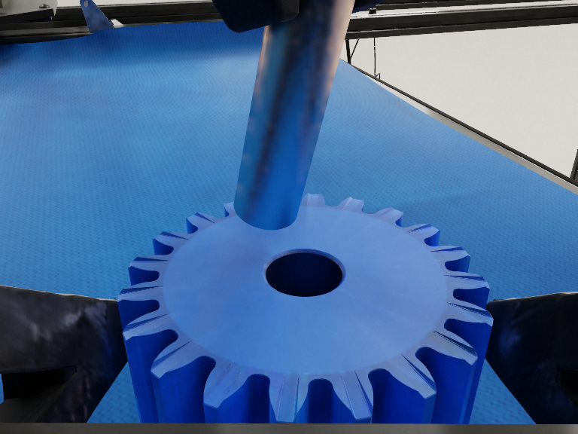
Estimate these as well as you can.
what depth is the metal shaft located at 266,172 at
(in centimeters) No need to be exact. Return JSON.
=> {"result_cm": 9}
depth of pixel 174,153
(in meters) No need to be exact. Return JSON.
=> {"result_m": 0.27}
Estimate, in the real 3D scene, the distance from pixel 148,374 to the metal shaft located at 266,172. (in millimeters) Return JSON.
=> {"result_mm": 38}
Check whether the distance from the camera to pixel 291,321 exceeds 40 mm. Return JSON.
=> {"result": true}
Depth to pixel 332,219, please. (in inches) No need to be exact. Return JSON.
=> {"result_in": 4}
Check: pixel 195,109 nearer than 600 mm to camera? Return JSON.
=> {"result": true}
